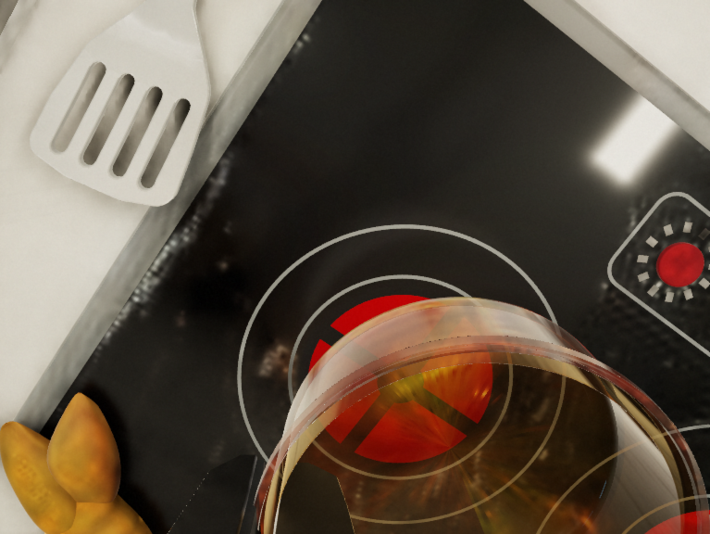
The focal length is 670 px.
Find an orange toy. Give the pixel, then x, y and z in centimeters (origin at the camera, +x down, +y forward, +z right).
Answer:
[46,469], at (5.6, 18.6, -8.5)

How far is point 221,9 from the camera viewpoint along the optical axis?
0.537ft

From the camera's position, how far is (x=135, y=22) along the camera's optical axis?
16.2 centimetres

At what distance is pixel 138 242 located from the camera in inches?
6.92

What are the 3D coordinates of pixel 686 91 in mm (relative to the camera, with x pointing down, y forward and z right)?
(-44, 170, 83)

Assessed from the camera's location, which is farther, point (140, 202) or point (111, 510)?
point (111, 510)

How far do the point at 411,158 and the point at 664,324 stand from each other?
0.083 metres

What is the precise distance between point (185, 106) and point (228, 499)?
0.318 ft

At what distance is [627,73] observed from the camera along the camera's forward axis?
0.164 metres

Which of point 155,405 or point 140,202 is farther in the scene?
point 155,405

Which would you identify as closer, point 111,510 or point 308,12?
point 308,12

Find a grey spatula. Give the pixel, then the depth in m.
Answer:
(148,36), 0.162 m

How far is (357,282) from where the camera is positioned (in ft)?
0.589

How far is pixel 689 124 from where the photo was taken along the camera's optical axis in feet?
0.550

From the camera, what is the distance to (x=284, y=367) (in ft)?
0.612

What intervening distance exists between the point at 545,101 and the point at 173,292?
4.23 inches

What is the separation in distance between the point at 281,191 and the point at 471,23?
62 millimetres

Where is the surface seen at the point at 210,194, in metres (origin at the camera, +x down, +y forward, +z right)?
(-0.019, 0.172, -0.037)

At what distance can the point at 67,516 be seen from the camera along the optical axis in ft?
0.615
